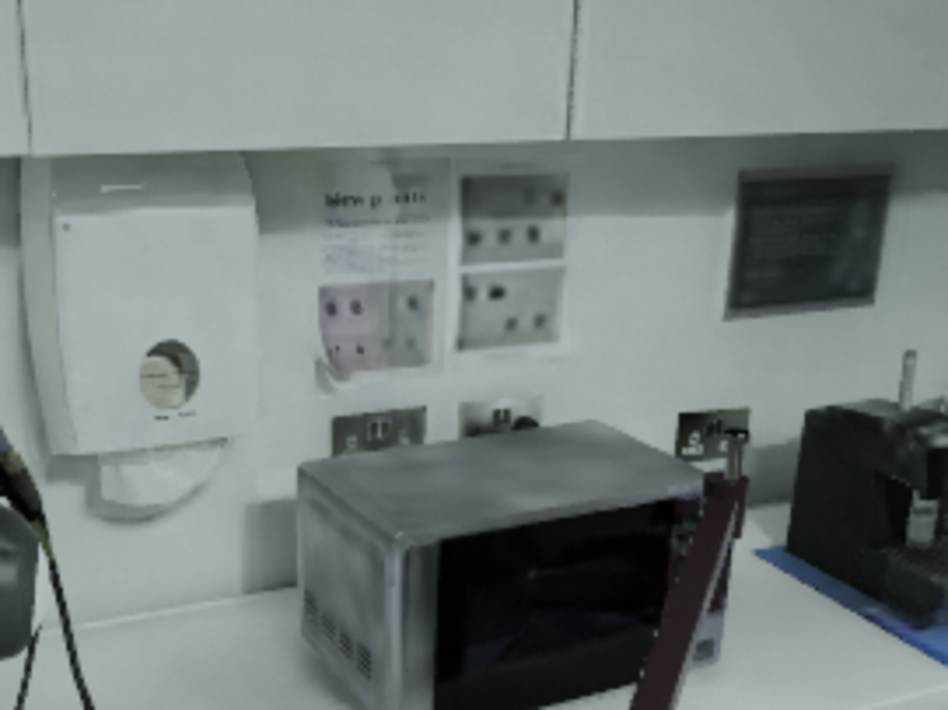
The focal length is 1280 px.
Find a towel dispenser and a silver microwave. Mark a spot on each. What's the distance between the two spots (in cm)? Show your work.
Towel dispenser: at (99, 274), depth ≈ 141.3 cm
Silver microwave: at (484, 540), depth ≈ 136.2 cm
Offset in the image plane ≈ 51.4 cm
Depth offset = 141.3 − 136.2 = 5.1 cm
Distance = √(offset in the image plane² + depth offset²) = √(51.4² + 5.1²) = 51.7 cm
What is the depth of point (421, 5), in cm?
130.8
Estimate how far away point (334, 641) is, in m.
1.521
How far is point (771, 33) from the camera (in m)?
1.500
